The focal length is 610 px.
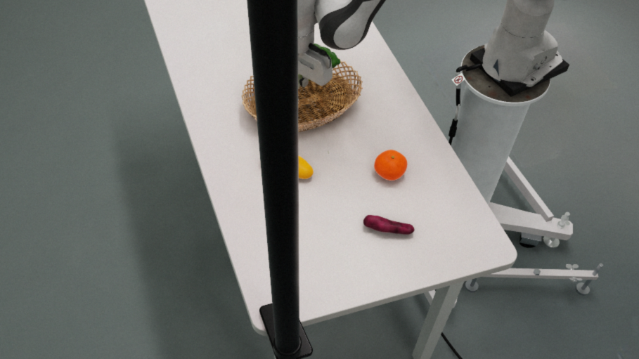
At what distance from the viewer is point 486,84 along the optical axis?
65.41 inches

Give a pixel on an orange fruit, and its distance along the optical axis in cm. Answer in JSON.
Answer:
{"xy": [383, 165], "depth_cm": 140.3}

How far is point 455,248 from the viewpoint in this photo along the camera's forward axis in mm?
1328

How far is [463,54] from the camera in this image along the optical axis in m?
2.85

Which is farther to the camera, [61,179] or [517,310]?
[61,179]

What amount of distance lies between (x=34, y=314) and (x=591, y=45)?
103.71 inches

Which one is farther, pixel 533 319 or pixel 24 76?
pixel 24 76

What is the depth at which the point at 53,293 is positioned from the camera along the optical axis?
2055 mm

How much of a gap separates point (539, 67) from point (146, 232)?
4.698 ft

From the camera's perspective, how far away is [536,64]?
162.1cm

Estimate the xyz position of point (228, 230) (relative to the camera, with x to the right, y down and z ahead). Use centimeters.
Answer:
(-20.0, 11.2, 134.2)

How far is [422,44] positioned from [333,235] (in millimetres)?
1780

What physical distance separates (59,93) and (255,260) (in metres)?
1.75

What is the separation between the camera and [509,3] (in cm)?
151.2

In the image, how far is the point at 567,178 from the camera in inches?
94.99

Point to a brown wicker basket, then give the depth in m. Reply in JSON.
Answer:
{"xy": [323, 98], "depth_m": 1.584}

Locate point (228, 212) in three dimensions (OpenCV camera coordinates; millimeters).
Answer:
(-206, 74, 1370)

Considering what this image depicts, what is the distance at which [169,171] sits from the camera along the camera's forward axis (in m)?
2.39
